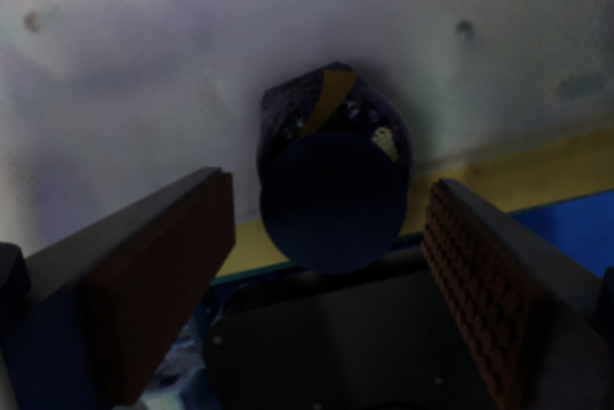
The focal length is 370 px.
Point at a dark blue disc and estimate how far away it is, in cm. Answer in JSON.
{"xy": [349, 187], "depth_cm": 10.6}
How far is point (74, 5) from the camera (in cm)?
10.5
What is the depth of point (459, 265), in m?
0.070
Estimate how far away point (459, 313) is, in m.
0.069
